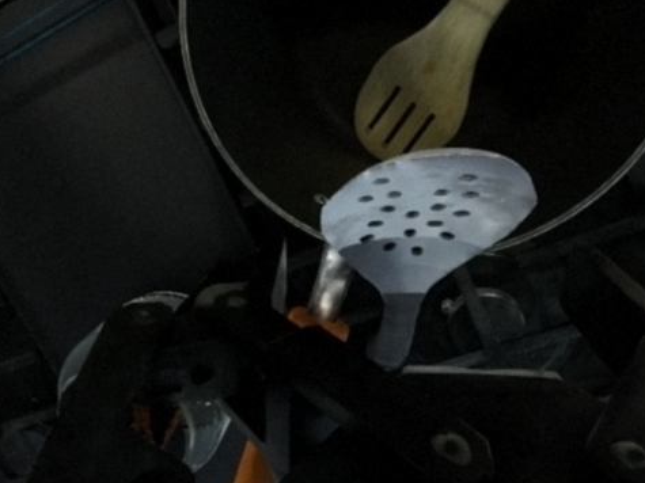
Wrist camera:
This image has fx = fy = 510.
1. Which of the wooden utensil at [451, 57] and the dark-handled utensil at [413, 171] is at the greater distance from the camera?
wooden utensil
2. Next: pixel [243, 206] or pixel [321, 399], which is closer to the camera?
pixel [321, 399]
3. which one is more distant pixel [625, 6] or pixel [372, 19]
pixel [372, 19]
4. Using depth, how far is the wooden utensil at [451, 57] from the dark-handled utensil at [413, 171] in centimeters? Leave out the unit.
14
